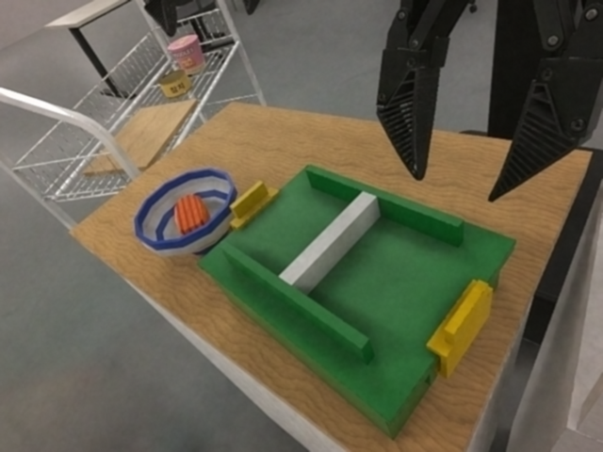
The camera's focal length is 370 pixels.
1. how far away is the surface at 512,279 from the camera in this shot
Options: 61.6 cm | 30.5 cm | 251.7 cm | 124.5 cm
30.5 cm
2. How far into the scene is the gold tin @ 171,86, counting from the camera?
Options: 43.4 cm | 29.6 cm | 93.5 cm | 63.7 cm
93.5 cm
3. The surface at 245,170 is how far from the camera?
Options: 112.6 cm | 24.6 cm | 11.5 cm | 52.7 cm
52.7 cm
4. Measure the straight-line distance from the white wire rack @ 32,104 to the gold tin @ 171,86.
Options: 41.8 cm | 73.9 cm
41.8 cm
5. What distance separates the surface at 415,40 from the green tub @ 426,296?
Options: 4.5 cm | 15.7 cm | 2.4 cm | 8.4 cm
15.7 cm
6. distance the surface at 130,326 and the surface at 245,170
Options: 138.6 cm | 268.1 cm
138.6 cm
